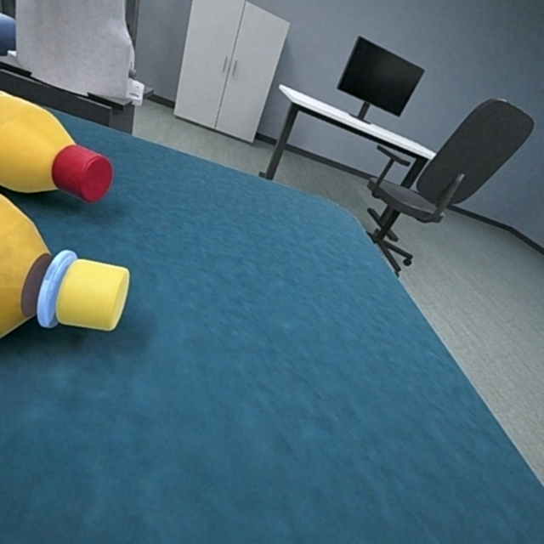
<question>Measured from the camera, is pixel [414, 499] farther than pixel [21, 461]? Reply YES or NO.</question>
<answer>YES</answer>
<question>At what distance from the camera does pixel [117, 426] appear in cm?</question>
<answer>about 12.5 cm</answer>
<question>how far pixel [117, 426] from pixel [414, 499]
Answer in cm.</question>
<answer>about 14.1 cm</answer>
